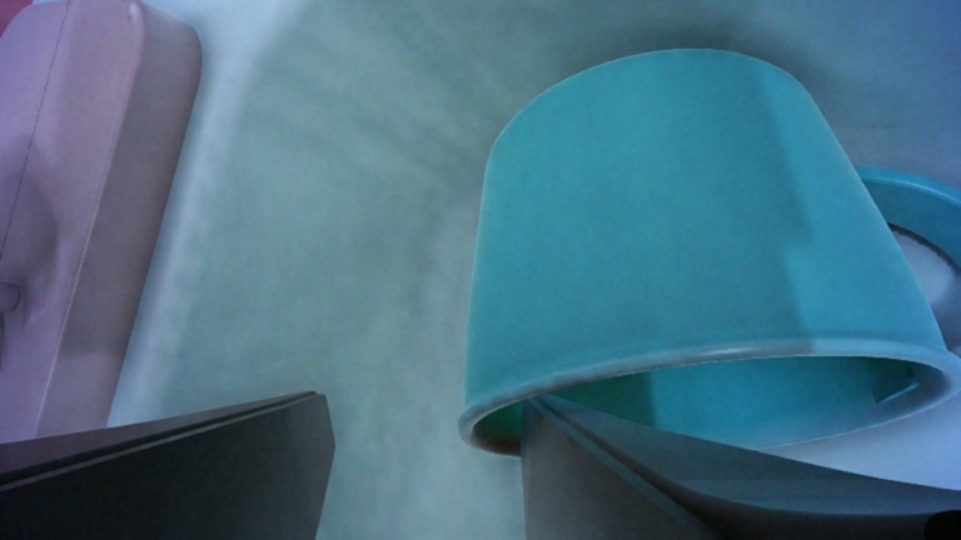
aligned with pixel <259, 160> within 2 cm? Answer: no
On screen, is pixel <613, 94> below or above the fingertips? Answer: above
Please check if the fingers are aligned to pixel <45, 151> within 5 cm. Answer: no
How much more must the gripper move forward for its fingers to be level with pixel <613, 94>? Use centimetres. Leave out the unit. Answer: 0.9
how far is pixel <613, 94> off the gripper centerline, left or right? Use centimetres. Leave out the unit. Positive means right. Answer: 2.3
